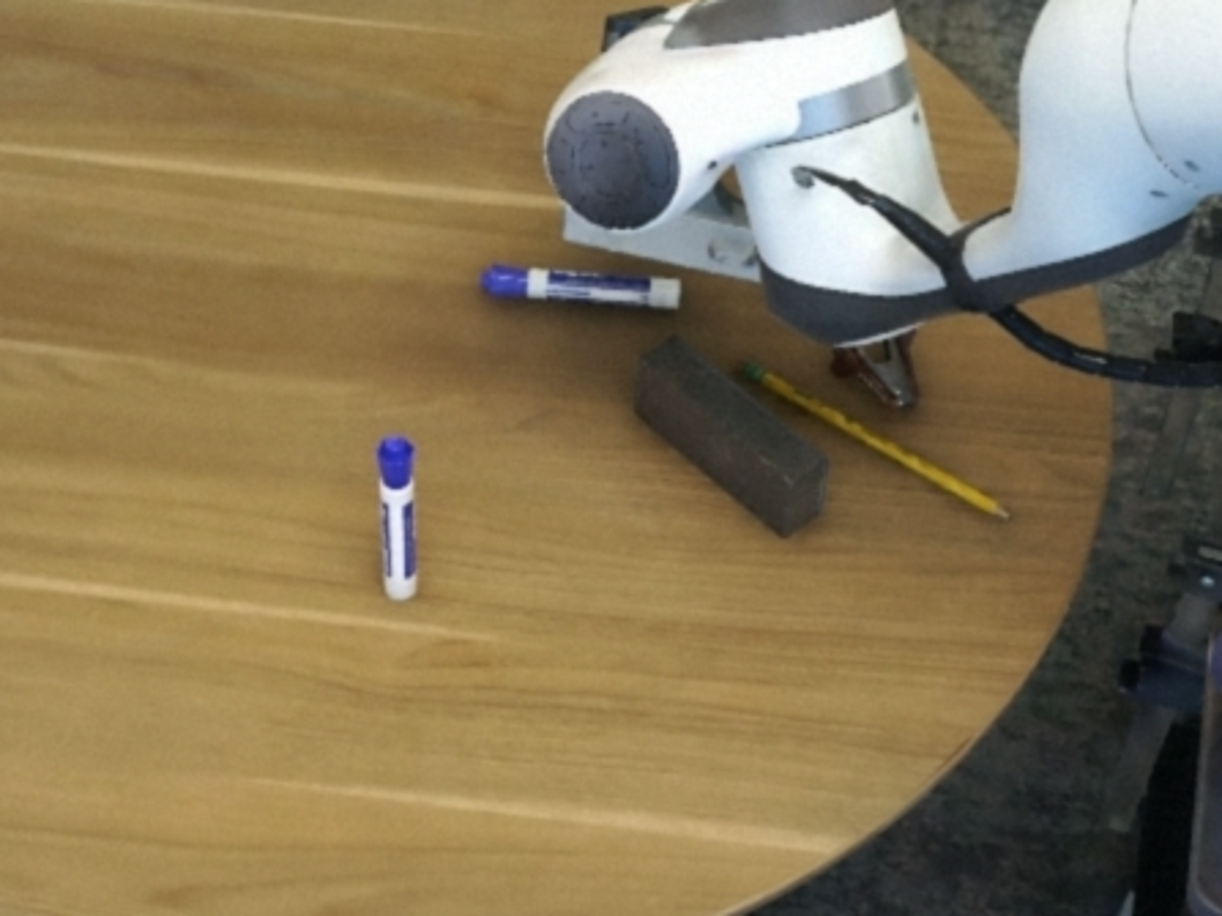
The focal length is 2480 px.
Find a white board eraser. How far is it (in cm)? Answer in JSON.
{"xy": [783, 485], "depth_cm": 135.3}
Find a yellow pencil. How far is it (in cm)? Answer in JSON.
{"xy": [865, 436], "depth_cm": 142.6}
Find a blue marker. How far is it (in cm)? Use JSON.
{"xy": [400, 583], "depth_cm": 134.2}
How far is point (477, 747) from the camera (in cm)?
128.7
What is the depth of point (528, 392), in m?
1.458
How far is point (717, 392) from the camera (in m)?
1.390
